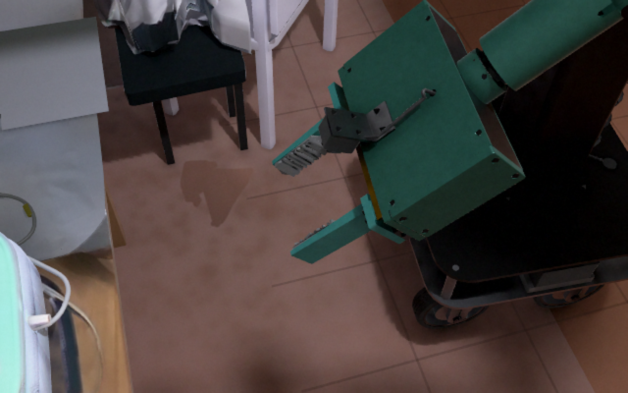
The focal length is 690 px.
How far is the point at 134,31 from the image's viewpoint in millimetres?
1479

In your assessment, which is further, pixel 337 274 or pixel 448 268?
pixel 337 274

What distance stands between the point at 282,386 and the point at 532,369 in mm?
561

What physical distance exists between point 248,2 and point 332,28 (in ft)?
1.46

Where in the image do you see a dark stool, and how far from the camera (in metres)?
[165, 75], 1.483 metres

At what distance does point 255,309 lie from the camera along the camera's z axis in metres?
1.62

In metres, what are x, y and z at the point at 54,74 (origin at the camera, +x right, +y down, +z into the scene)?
(-0.379, -0.178, 1.008)

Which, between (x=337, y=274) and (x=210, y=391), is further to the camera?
(x=337, y=274)

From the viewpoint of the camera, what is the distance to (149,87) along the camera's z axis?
1.46 meters

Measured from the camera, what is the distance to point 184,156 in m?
1.89

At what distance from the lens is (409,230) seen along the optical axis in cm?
47.4

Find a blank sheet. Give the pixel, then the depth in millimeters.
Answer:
(32, 90), 987 millimeters

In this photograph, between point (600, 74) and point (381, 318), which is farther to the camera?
point (381, 318)

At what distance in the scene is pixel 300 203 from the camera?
180.7 centimetres

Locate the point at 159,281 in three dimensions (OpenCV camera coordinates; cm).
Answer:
(-37.2, 20.4, 166.2)

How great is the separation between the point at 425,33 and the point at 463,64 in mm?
45

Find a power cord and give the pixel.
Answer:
[55,319]

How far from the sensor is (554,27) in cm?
43.0

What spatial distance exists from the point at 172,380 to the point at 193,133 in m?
0.72

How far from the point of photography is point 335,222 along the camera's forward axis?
0.50 meters
